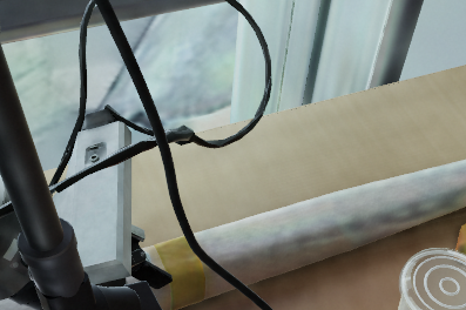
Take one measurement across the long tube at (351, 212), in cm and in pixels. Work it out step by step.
Physical size ≈ 7.1 cm
Edge pixels: (345, 189), (361, 245)
Size in the image = √((361 - 345)² + (245 - 189)²) = 58 px
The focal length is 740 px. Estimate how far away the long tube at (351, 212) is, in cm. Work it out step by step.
Depth = focal length × physical size / size in the image = 740 × 7.1 / 58 = 90.6 cm
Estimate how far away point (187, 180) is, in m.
0.947
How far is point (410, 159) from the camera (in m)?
1.003
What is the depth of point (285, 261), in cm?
84.8
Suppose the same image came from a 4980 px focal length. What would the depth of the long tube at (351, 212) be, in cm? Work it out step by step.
Depth = focal length × physical size / size in the image = 4980 × 7.1 / 58 = 609.6 cm
